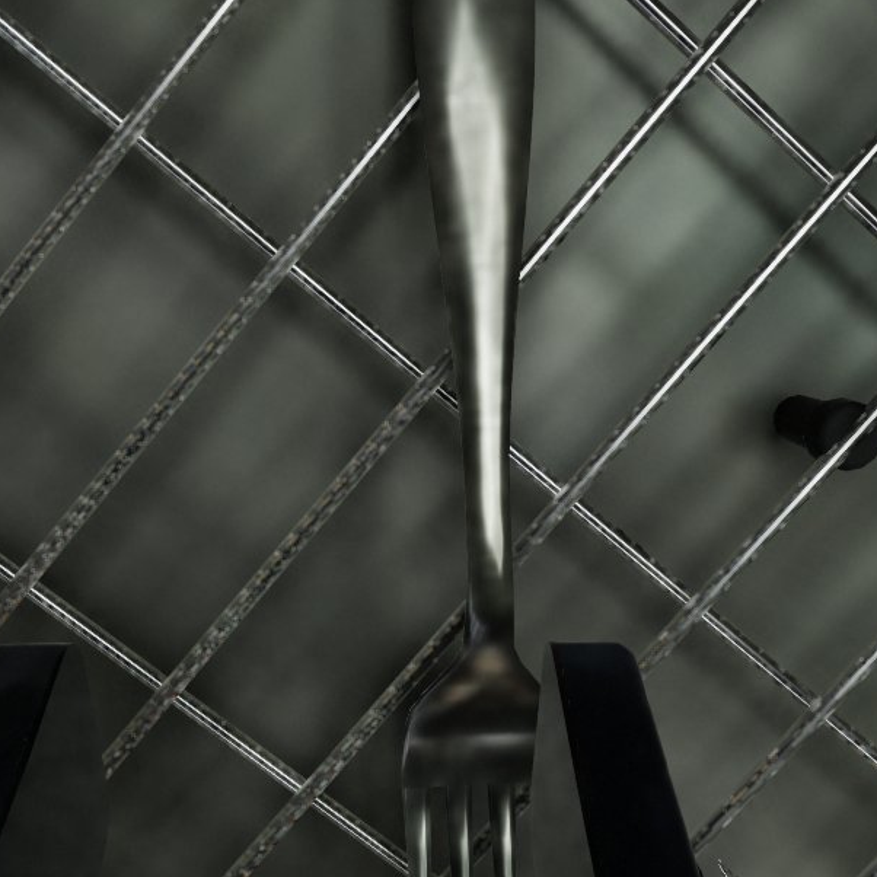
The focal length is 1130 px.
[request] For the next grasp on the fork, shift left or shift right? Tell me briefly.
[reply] Going by the photo, right.
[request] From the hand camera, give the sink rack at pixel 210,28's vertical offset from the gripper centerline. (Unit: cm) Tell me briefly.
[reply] About 4.0 centimetres up.
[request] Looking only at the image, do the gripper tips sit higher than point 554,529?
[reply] No.
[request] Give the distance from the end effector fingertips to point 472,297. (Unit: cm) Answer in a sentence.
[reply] It's 7.2 centimetres.
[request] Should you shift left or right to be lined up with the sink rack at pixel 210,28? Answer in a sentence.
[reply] I'd say left.
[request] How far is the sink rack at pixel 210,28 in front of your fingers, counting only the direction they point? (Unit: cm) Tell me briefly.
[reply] Close to 9.0 centimetres.
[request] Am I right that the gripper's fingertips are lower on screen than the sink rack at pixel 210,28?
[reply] Yes.
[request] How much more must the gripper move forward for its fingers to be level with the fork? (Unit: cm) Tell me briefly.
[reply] Approx. 8.5 centimetres.
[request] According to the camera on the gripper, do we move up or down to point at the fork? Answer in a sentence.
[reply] That's a move up.
